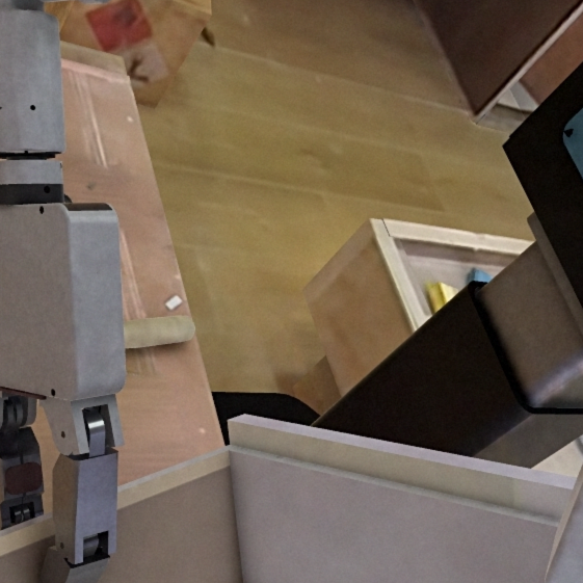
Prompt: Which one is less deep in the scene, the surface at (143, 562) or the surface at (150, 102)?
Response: Measured from the camera, the closer of the surface at (143, 562) and the surface at (150, 102) is the surface at (143, 562).

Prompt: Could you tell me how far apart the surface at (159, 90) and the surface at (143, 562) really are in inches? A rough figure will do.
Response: The straight-line distance between the surface at (159, 90) and the surface at (143, 562) is 58 inches.

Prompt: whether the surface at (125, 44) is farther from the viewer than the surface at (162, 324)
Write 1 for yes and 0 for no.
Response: 1

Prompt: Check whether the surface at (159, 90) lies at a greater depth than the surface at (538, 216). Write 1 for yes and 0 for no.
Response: 1

